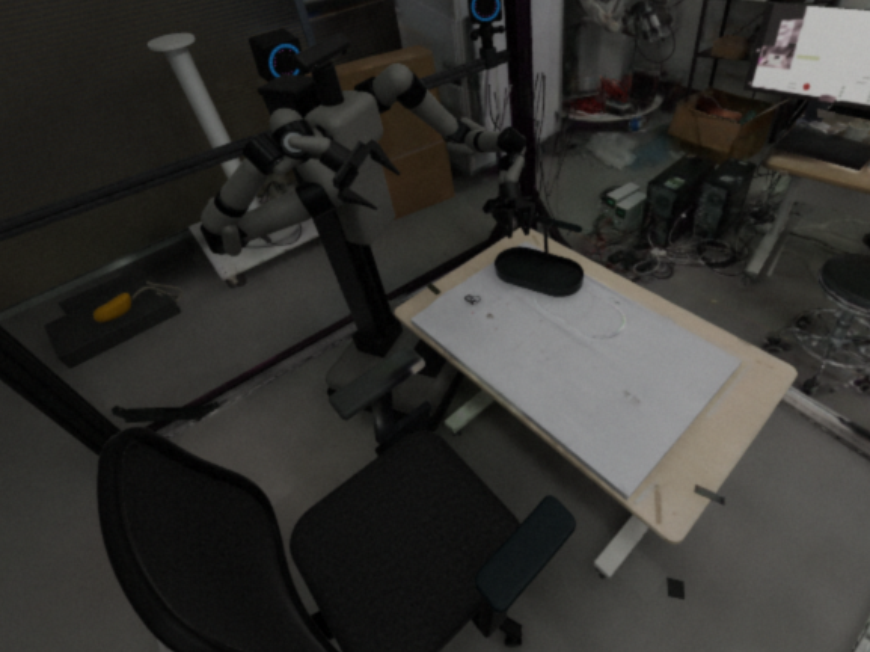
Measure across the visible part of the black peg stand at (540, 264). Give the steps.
Real size: about 22.7 cm
Edges: (534, 291), (552, 219)
Size in pixels = sqrt((552 - 534)^2 + (291 - 219)^2) = 74 px
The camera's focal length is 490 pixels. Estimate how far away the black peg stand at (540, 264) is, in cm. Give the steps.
Distance from the camera = focal length * real size / size in pixels = 490 * 22.7 / 74 = 150.3 cm
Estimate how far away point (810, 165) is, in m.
1.965
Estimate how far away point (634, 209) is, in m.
2.676
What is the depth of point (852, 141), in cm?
205.7
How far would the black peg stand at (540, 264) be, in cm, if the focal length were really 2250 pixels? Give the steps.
Distance from the camera = focal length * real size / size in pixels = 2250 * 22.7 / 74 = 690.2 cm
